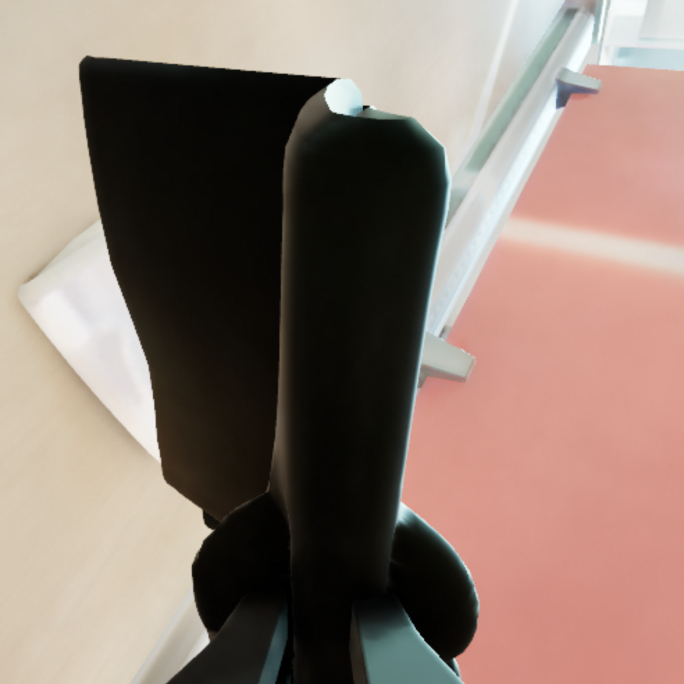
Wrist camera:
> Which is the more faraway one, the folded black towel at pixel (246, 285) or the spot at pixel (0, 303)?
The spot at pixel (0, 303).
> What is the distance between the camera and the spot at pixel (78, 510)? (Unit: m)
Around 0.35 m.
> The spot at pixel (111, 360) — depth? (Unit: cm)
Around 33 cm.
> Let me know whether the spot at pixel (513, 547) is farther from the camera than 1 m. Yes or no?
No.
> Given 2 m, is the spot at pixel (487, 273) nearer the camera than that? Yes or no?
Yes.
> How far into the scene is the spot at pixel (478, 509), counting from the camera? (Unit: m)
Around 0.55 m.
